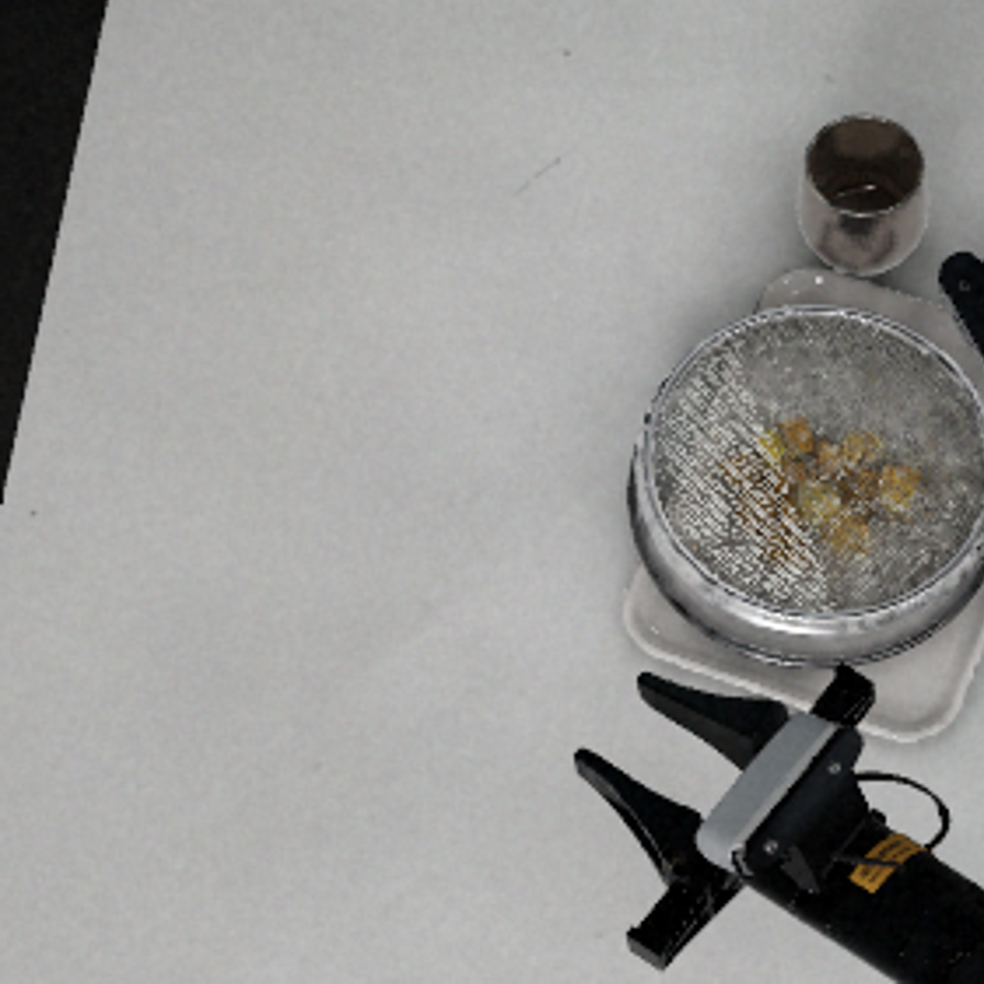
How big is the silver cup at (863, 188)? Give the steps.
True size ≈ 9.0 cm
Edge pixels: (863, 115), (863, 275)
Apparent size = 275 − 115 = 160 px
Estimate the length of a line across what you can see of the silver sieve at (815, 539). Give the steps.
True size ≈ 20.5 cm
Edge pixels: (815, 304), (815, 667)
Apparent size = 667 − 304 = 363 px
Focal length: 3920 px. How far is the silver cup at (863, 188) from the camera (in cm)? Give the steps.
Distance = focal length × true size ÷ apparent size = 3920 × 9.0 ÷ 160 = 220.5 cm
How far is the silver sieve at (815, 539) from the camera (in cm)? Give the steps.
Distance = focal length × true size ÷ apparent size = 3920 × 20.5 ÷ 363 = 221.4 cm
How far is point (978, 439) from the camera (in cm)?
213.7
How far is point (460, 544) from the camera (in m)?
2.155
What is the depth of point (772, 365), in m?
2.208
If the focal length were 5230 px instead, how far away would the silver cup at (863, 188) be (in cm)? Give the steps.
Distance = focal length × true size ÷ apparent size = 5230 × 9.0 ÷ 160 = 294.2 cm
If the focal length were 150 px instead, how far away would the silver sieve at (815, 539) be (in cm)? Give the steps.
Distance = focal length × true size ÷ apparent size = 150 × 20.5 ÷ 363 = 8.5 cm
